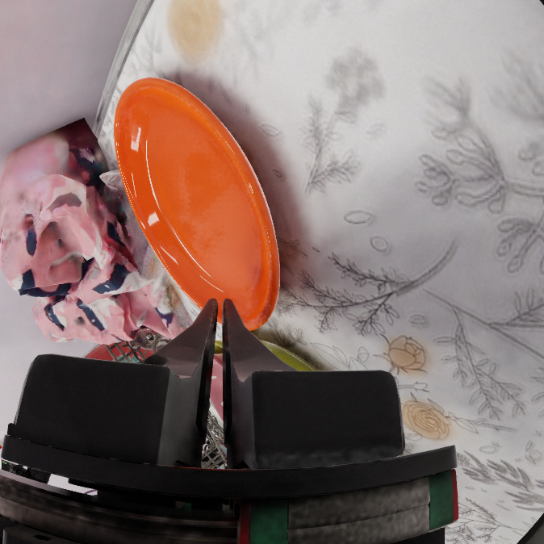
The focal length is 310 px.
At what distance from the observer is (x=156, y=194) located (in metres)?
0.203

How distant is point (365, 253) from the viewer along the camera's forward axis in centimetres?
10.8

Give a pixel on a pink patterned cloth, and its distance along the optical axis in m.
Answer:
(51, 203), 0.203 m

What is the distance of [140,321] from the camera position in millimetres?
332

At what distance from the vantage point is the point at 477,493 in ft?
0.355

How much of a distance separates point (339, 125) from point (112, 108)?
195 millimetres

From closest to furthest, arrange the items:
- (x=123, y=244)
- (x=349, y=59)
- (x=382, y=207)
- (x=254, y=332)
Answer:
(x=349, y=59) < (x=382, y=207) < (x=254, y=332) < (x=123, y=244)

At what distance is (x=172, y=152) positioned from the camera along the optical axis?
0.158m

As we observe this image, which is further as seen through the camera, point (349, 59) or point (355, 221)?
point (355, 221)

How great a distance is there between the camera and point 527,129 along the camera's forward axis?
4.9 cm

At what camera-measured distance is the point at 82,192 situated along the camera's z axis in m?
0.222

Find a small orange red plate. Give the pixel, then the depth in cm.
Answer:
(187,221), 19.0 cm

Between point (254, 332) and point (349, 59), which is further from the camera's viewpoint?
point (254, 332)

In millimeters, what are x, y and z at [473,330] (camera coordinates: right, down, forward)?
(67, 17, 86)

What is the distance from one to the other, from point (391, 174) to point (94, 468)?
95 mm

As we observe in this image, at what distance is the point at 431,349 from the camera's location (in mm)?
103

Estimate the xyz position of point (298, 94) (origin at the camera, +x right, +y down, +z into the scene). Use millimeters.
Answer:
(10, -58, 91)

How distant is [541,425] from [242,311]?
0.159 meters

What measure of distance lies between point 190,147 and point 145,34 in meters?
0.072
